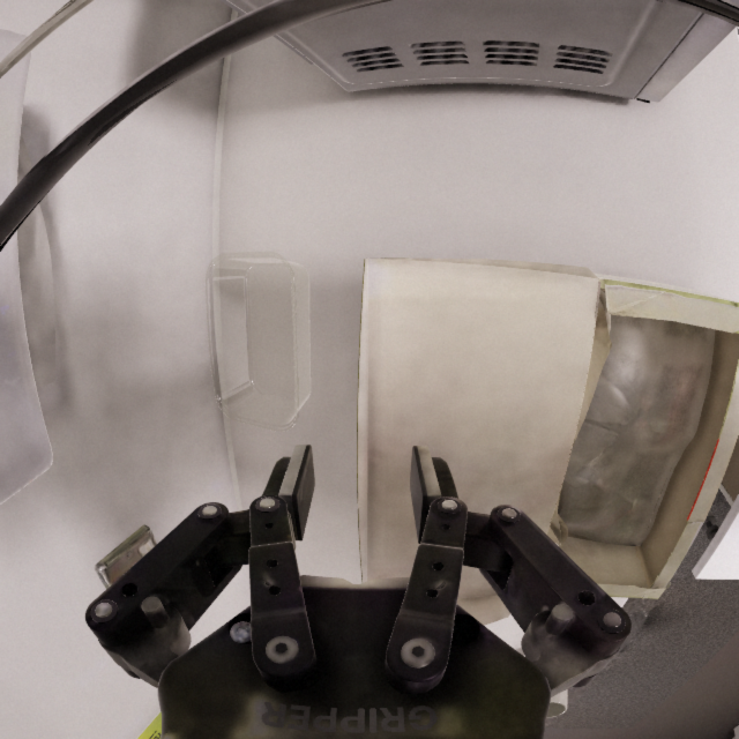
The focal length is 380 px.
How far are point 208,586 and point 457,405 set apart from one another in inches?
6.35

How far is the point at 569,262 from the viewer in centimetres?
29.2

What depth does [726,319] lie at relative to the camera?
0.512 feet

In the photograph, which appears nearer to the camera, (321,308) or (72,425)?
(72,425)

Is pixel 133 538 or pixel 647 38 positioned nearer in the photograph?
pixel 647 38

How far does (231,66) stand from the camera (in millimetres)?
332

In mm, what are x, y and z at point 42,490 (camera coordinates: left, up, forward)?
(281, -103, 231)

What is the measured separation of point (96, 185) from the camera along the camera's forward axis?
0.24m

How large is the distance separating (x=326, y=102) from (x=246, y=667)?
0.42 meters

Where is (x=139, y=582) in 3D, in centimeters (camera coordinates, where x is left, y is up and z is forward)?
(6.0, -5.5, 7.5)

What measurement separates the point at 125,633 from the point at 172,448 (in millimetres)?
370

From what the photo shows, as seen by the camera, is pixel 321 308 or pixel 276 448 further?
pixel 276 448

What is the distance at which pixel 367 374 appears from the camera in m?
0.21

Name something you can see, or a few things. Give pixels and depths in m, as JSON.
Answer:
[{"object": "clear plastic tray", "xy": [261, 328], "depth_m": 0.417}]

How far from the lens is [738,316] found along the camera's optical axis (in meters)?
0.15

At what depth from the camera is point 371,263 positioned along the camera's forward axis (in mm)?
197

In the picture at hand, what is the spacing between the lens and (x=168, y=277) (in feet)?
1.15

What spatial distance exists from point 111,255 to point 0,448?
22.1cm
